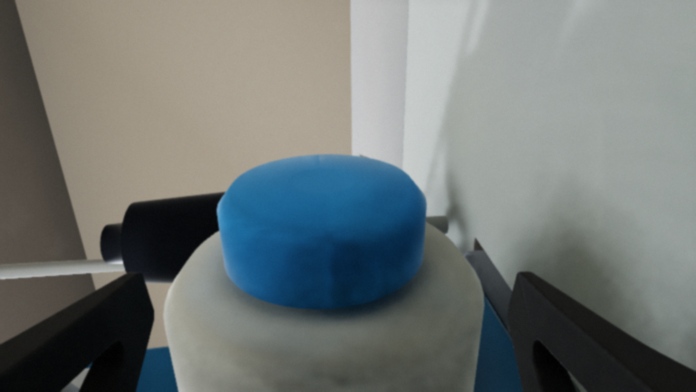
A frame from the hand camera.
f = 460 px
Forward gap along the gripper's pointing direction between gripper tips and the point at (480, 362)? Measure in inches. Approximately 1.2in.
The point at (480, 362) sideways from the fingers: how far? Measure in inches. Just about 2.0in right.
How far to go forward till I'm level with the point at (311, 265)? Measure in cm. It's 0.8cm.
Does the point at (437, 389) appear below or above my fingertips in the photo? The point at (437, 389) appears below the fingertips in the photo.
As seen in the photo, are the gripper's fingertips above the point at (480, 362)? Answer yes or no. Yes.
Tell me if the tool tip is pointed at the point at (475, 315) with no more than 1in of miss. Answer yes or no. No
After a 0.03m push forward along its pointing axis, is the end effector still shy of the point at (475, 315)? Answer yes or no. No
